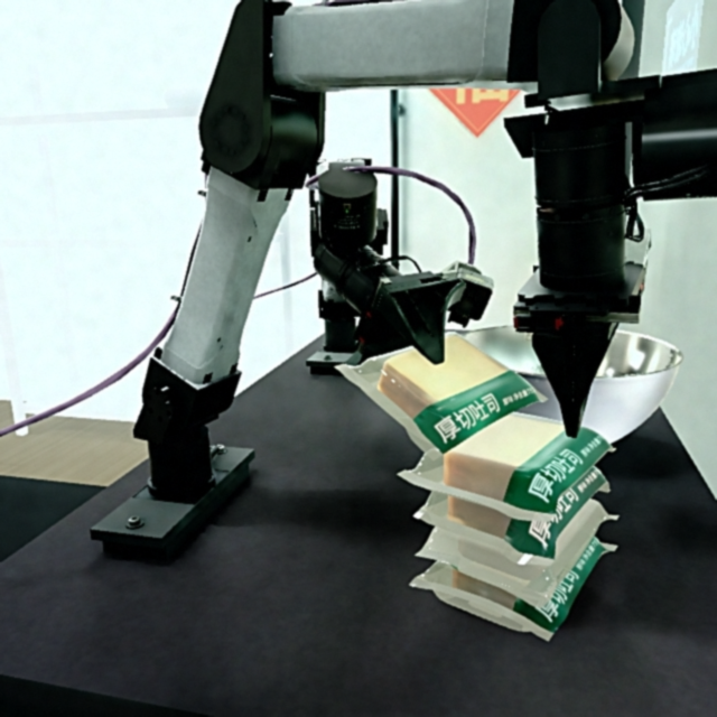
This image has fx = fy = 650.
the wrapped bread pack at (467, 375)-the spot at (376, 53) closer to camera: spot at (376, 53)
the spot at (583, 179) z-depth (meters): 0.403
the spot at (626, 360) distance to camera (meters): 0.896
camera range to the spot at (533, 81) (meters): 0.397
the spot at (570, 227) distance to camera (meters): 0.417
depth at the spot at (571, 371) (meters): 0.453
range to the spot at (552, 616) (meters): 0.469
